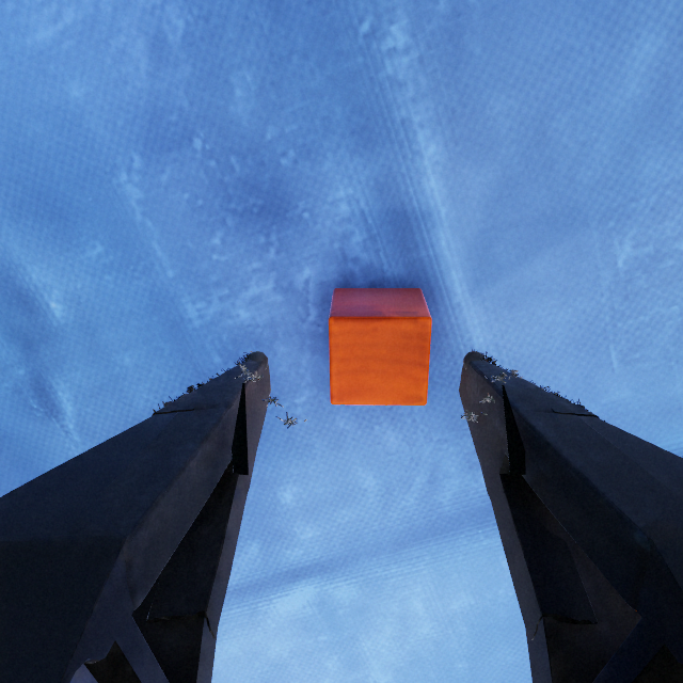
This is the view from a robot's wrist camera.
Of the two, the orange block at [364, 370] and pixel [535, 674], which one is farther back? Measured from the camera, the farther of the orange block at [364, 370] and pixel [535, 674] is the orange block at [364, 370].
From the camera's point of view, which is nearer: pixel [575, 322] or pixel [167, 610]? Between pixel [575, 322] and pixel [167, 610], the one more in the foreground is pixel [167, 610].
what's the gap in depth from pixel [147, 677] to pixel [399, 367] The camera's distance to pixel [399, 367] is greater than its distance to pixel [147, 677] by 6.3 cm.
